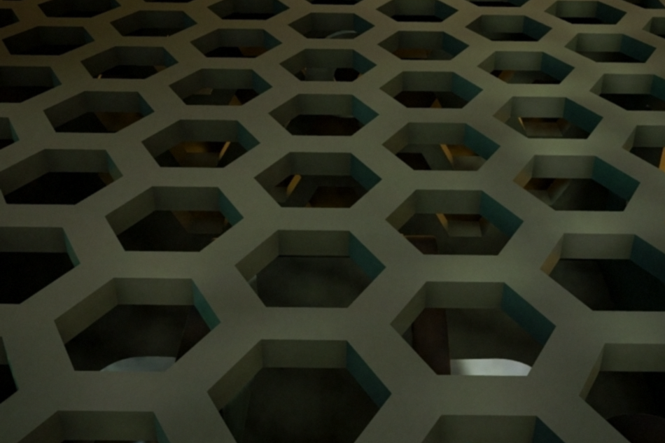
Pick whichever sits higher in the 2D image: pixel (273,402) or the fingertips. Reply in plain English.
The fingertips are higher in the 2D image.
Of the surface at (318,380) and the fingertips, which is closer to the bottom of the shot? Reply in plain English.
The surface at (318,380) is nearer the bottom of the shot than the fingertips.
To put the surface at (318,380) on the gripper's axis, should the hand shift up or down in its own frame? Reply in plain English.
In gripper coordinates, pointing straight at the surface at (318,380) requires the gripper to move down.
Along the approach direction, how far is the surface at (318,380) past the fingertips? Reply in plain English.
Along the tool axis, the surface at (318,380) sits beyond the tool tip by 0.01 meters.
